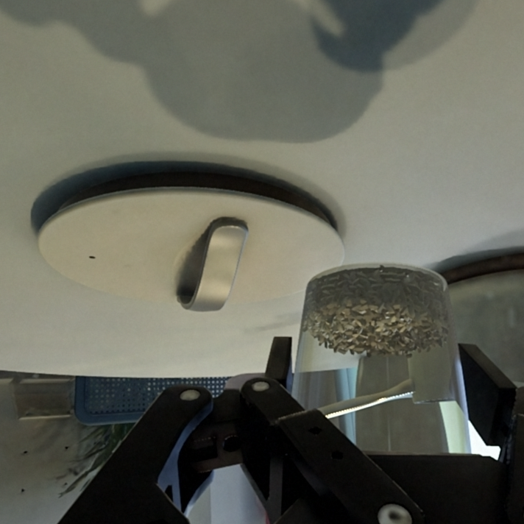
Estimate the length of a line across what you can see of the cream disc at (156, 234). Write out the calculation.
Physical size ≈ 18.4 cm
Edges: (47, 219), (342, 261)
Apparent size = √((342 − 47)² + (261 − 219)²) = 298 px
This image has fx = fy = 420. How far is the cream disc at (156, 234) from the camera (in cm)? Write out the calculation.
Depth = focal length × physical size ÷ apparent size = 420 × 18.4 ÷ 298 = 25.9 cm
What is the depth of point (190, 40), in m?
0.146
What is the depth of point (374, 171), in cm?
23.3
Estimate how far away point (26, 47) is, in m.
0.143
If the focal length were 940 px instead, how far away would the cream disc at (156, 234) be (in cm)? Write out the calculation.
Depth = focal length × physical size ÷ apparent size = 940 × 18.4 ÷ 298 = 58.0 cm
